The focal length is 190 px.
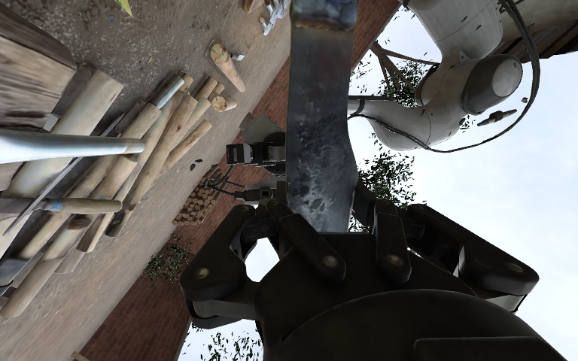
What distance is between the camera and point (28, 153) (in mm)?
180

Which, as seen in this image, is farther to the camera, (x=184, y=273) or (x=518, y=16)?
(x=518, y=16)

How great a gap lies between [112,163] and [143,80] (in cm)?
22.4

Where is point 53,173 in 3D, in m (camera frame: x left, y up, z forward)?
(0.414, 0.013, 0.341)

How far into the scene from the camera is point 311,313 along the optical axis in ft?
0.206

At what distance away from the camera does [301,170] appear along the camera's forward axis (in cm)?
14.6

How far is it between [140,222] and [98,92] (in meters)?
1.320

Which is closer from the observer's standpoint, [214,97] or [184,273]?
[184,273]

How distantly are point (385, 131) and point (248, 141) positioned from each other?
33.2cm

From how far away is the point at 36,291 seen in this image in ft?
1.620

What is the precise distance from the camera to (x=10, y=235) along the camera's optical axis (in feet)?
1.115

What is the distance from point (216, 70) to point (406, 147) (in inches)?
34.37

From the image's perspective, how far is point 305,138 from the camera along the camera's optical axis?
0.138 metres

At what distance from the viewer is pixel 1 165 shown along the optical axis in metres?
0.189

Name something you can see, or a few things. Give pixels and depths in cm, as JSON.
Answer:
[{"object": "knife", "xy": [89, 202], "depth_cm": 43.1}]

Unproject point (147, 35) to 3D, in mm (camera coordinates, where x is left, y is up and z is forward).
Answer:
(306, 313, 418)

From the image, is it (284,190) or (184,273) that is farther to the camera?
(284,190)

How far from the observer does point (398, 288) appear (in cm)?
7.2
